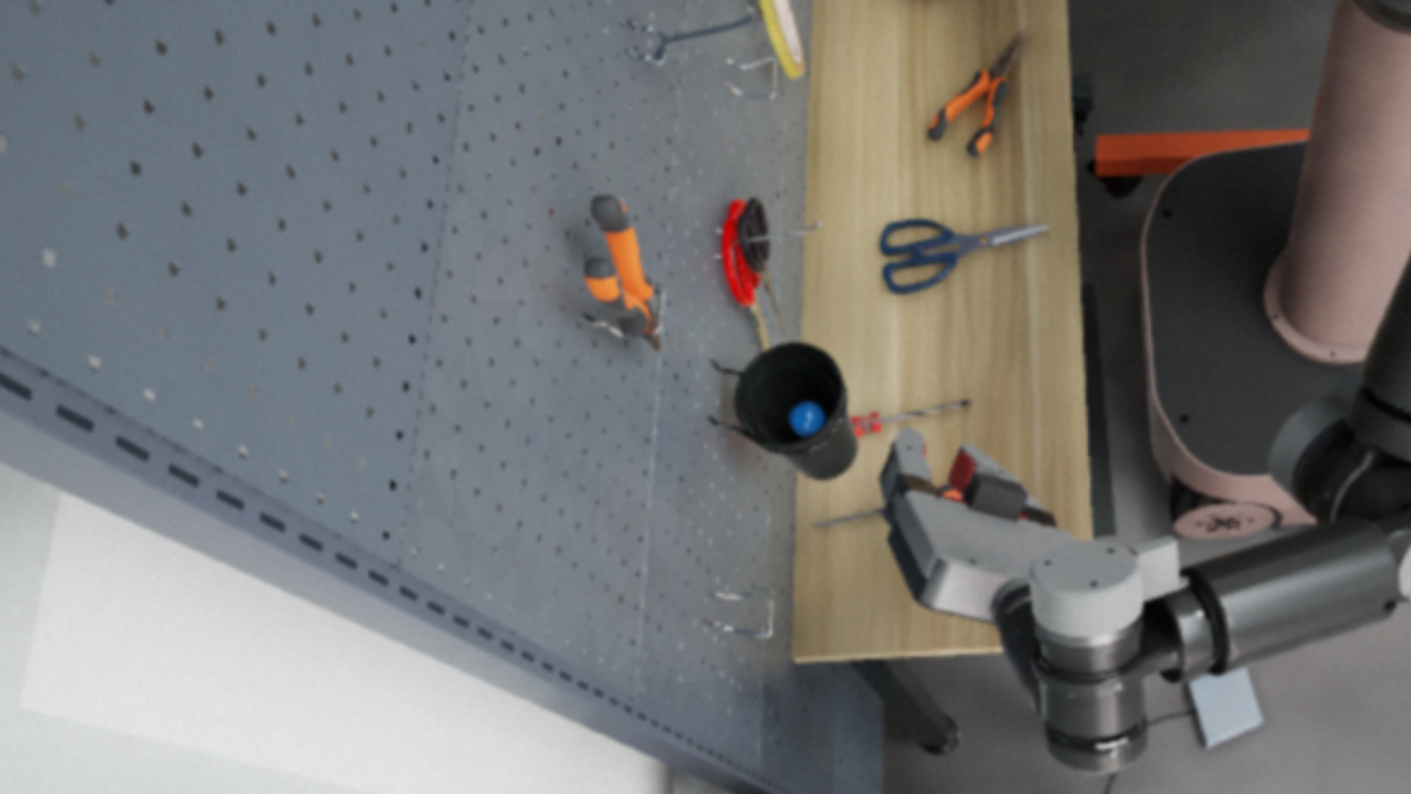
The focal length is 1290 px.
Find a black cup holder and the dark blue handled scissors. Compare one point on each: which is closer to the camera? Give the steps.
Black cup holder: pixel (775, 382), depth: about 109.9 cm
Dark blue handled scissors: pixel (946, 237), depth: about 137.8 cm
Compare the depths: 109.9 < 137.8
Closer to the camera: black cup holder
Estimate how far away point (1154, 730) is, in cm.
182.2
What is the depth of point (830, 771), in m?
1.444
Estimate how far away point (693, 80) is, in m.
1.060
